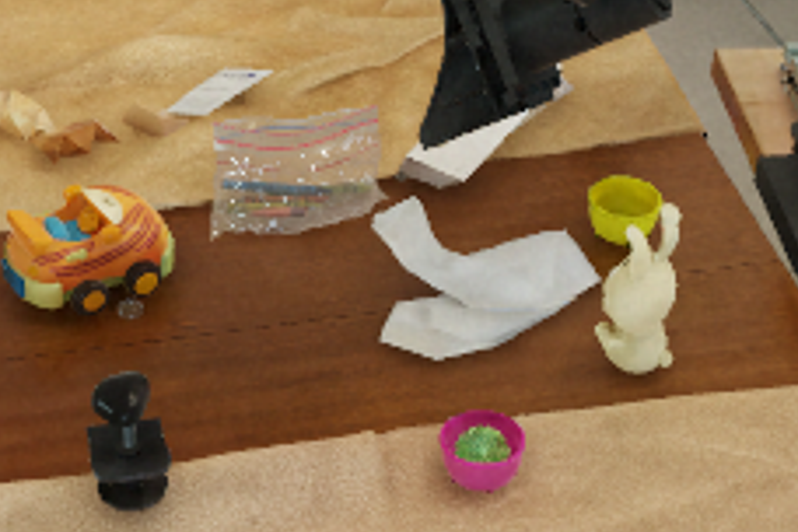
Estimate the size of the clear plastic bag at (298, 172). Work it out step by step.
Actual size ≈ 13.0 cm
Opposite edges: (214, 181), (377, 165)
Apparent size = √((377 - 214)² + (181 - 165)²) = 164 px
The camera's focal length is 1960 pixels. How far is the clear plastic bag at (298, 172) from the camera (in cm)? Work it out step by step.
Distance from the camera = focal length · actual size / apparent size = 1960 · 13.0 / 164 = 155.4 cm
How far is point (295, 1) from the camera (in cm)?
180.0
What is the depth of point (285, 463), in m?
1.319
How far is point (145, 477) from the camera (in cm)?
124.5
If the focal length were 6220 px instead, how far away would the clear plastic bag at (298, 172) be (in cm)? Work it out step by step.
Distance from the camera = focal length · actual size / apparent size = 6220 · 13.0 / 164 = 493.0 cm
